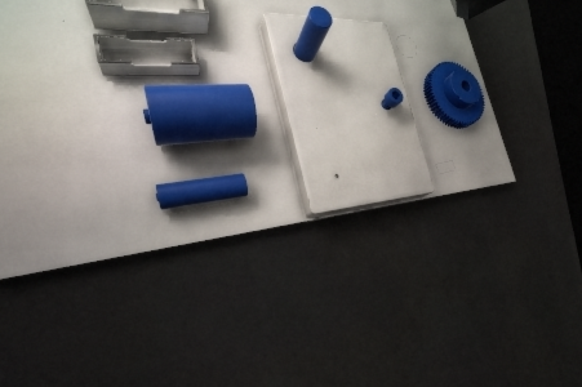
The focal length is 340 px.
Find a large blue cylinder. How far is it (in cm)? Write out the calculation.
Pixel: (165, 114)
Edge pixels: (199, 85), (200, 141)
Size in the image = sqrt((200 - 199)**2 + (141 - 85)**2) = 56 px
Actual size ~ 3.2 cm
Distance from the camera = focal length * actual size / size in the image = 340 * 3.2 / 56 = 19.4 cm
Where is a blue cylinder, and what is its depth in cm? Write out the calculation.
Pixel: (309, 43)
Edge pixels: (299, 59), (324, 9)
Size in the image = sqrt((324 - 299)**2 + (59 - 9)**2) = 56 px
Actual size ~ 3.8 cm
Distance from the camera = focal length * actual size / size in the image = 340 * 3.8 / 56 = 23.1 cm
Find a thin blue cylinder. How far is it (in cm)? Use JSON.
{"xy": [170, 195], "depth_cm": 19.3}
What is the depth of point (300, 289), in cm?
23.2
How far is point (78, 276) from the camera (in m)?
0.19
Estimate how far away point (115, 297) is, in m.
0.19
